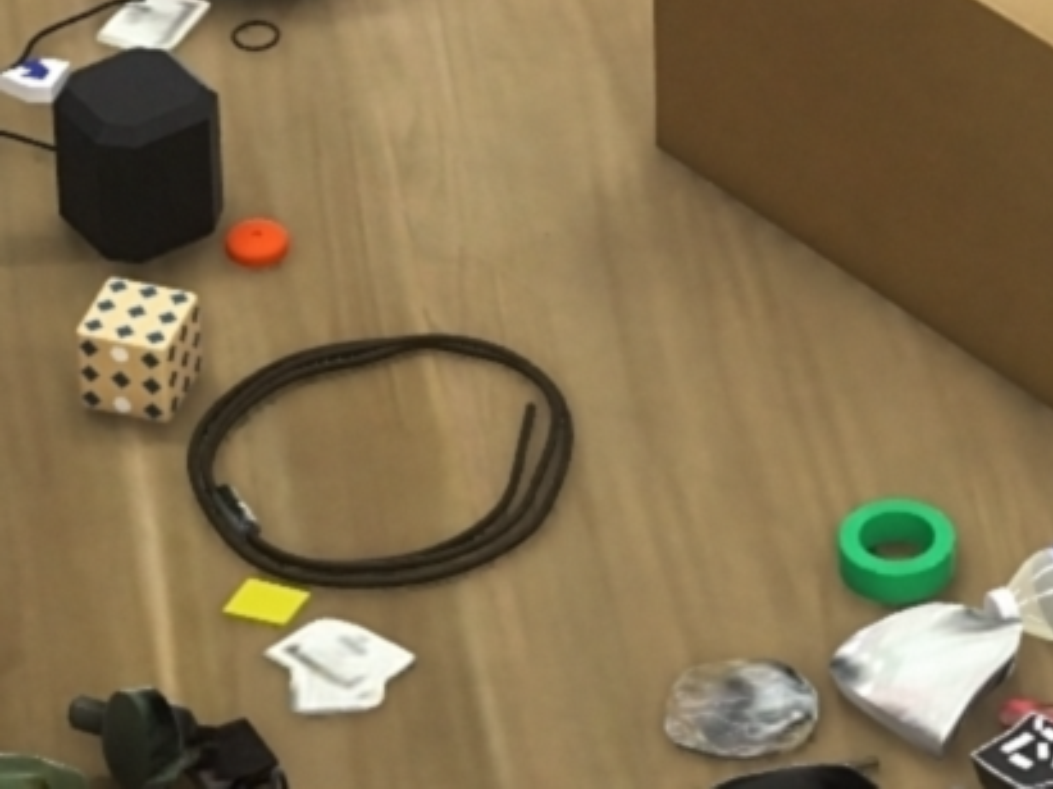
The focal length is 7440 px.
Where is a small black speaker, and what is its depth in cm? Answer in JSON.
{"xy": [152, 101], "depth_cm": 437.7}
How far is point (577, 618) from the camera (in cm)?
415.5
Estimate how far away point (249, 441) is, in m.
4.276
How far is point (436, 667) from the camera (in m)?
4.119
